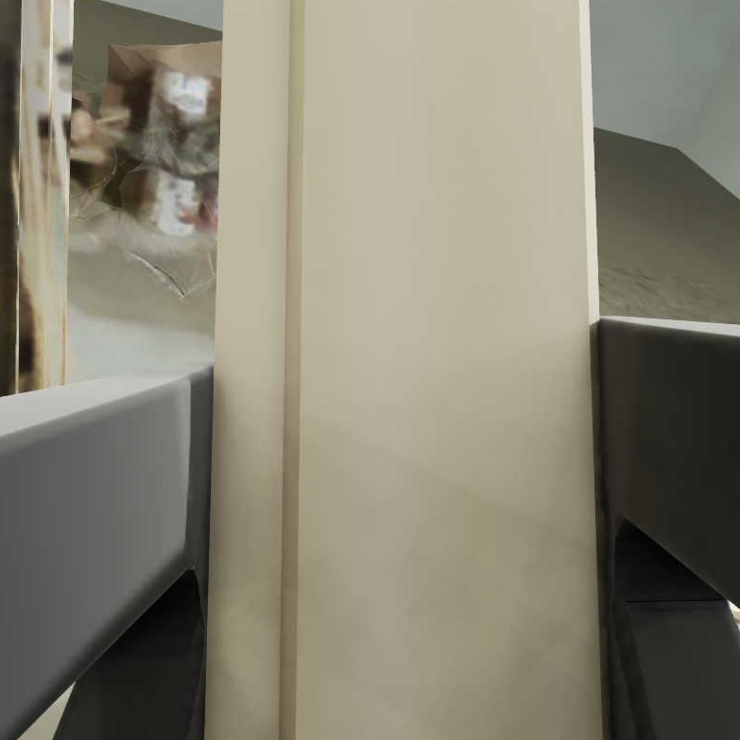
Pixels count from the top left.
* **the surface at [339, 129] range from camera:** 6.6 centimetres
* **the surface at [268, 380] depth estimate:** 6.5 centimetres
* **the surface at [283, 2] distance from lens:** 6.8 centimetres
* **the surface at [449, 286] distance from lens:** 6.4 centimetres
